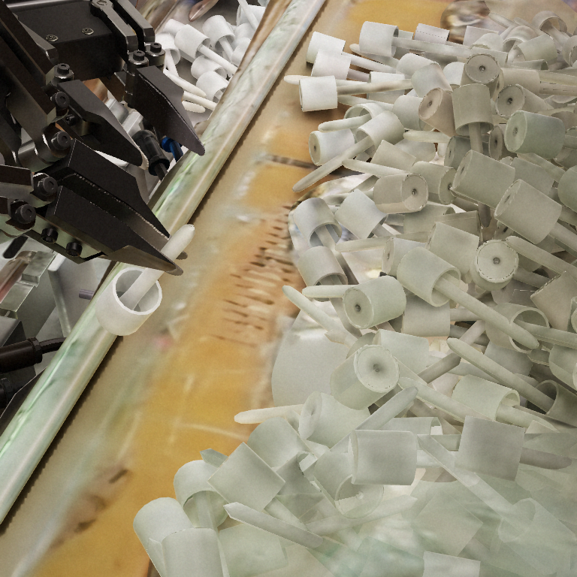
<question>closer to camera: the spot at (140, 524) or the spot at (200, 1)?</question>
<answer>spot at (140, 524)</answer>
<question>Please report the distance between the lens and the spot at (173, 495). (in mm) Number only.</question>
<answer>486</answer>
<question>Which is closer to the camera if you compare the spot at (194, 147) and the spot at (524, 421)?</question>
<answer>spot at (524, 421)</answer>
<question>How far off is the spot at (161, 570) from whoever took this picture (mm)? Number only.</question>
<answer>415</answer>
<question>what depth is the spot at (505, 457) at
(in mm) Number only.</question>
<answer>403</answer>
